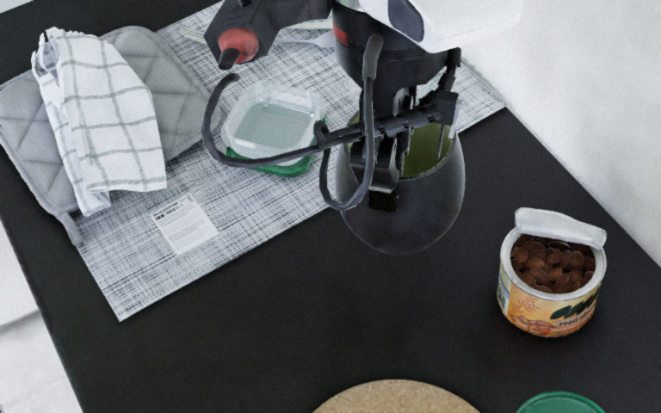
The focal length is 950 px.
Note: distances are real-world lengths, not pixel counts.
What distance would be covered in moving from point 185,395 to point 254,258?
0.15 m

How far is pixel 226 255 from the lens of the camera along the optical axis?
88.9cm

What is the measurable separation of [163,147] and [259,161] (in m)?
0.41

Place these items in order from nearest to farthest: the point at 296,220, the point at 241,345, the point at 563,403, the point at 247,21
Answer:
the point at 247,21 → the point at 563,403 → the point at 241,345 → the point at 296,220

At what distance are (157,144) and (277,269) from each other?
18.3 cm

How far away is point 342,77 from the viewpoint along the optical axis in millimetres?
1021

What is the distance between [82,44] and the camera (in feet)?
3.22

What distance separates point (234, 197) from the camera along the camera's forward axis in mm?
931

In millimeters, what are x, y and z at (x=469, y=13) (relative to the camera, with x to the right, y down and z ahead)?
(76, -106, 520)

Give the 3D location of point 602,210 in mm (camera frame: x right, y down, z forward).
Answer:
(255, 4, 892)

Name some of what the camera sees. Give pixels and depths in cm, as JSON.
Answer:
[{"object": "silver utensil", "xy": [325, 40], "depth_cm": 105.5}, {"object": "opened food can", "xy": [528, 309], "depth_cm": 78.9}, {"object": "white checked towel", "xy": [101, 156], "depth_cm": 91.5}]

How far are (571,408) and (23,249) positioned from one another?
52.4cm

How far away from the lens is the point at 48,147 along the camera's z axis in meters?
0.97

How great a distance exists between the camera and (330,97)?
100.4cm

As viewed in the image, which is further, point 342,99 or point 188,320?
point 342,99

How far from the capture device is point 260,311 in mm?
851

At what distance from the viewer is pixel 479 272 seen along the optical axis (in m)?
0.86

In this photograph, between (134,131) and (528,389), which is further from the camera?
(134,131)
